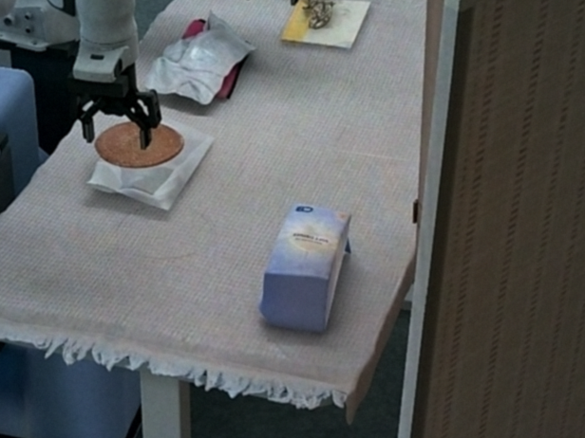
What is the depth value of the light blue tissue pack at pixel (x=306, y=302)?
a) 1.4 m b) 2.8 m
b)
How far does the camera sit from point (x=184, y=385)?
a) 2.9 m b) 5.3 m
a)
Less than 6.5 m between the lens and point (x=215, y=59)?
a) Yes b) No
a)
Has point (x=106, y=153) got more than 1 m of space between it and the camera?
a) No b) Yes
b)
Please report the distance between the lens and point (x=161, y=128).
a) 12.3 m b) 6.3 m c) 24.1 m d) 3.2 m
d)
